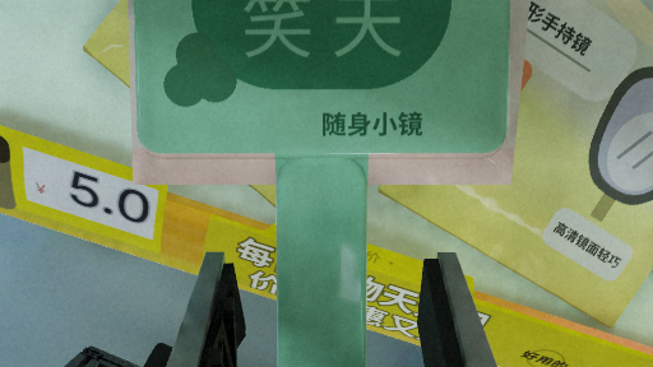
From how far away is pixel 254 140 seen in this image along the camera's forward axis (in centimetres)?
14.7

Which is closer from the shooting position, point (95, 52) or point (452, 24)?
point (452, 24)

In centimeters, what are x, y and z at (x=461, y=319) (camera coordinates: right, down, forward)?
(2.5, 2.5, 11.4)

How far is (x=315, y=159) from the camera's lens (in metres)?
0.148

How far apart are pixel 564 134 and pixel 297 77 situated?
4.57 inches

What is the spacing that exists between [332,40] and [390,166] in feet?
0.107

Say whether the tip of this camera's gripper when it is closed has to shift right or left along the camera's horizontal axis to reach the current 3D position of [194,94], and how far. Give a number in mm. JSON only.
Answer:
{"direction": "left", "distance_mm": 32}

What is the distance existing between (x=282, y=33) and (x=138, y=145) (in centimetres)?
4.4

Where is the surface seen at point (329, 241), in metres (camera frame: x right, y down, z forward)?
(0.001, 0.014, 0.150)

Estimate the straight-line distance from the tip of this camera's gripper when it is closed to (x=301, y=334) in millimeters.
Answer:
22

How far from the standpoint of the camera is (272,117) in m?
0.147

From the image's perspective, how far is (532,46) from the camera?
0.213m

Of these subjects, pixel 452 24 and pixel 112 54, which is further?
pixel 112 54

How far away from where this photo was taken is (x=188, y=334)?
0.111m

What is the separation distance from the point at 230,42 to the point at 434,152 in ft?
0.178

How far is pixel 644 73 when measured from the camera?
217mm

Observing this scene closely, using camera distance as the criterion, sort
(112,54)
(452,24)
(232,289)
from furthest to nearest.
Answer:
(112,54)
(452,24)
(232,289)

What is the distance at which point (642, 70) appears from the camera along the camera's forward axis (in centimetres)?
21.7

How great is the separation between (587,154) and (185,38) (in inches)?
5.82

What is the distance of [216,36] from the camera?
14.5cm

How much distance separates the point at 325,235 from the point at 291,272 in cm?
1.2

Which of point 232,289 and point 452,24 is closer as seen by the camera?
point 232,289

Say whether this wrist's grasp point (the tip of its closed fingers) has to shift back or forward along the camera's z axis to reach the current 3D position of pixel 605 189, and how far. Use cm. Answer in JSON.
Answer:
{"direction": "forward", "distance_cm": 8.7}

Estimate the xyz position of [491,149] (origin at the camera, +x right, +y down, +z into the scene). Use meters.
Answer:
(0.039, -0.008, 0.147)

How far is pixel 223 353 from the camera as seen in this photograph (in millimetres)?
115

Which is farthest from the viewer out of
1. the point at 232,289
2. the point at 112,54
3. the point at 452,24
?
the point at 112,54

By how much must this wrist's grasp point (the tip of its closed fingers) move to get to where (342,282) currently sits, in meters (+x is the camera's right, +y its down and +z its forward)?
(0.003, 0.001, 0.015)
